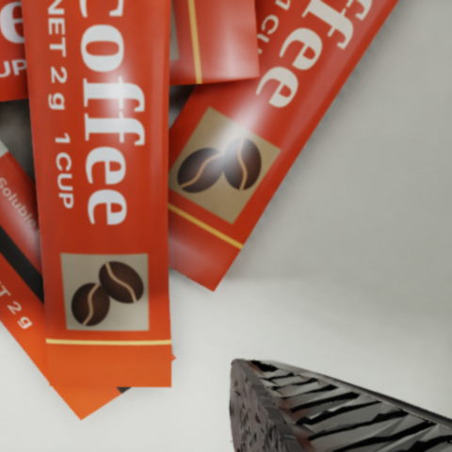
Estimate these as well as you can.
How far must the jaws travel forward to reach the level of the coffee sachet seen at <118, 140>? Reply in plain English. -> About 2.4 centimeters along the axis.
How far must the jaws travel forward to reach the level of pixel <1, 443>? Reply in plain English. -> About 3.9 centimeters along the axis.
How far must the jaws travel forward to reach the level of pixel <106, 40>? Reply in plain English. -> About 2.3 centimeters along the axis.
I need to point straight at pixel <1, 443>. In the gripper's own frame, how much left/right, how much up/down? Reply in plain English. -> Shift 2.5 centimeters left and 3.7 centimeters down.
